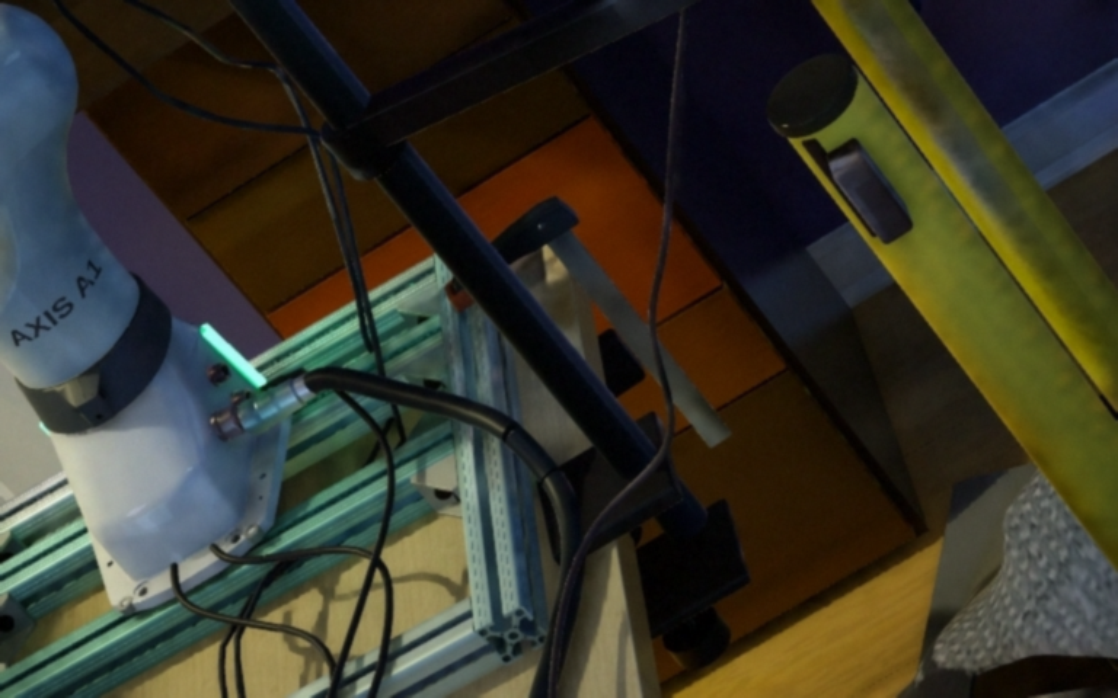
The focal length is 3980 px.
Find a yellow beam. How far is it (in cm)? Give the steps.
Location: (938, 253)
Edges: (937, 334), (1010, 277)
Size in the image = sqrt((1010 - 937)^2 + (334 - 277)^2) = 93 px
True size ≈ 6.1 cm
Depth = focal length * true size / size in the image = 3980 * 6.1 / 93 = 261.1 cm
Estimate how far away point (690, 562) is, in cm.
272.9
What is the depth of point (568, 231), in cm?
287.2
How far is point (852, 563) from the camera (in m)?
3.824
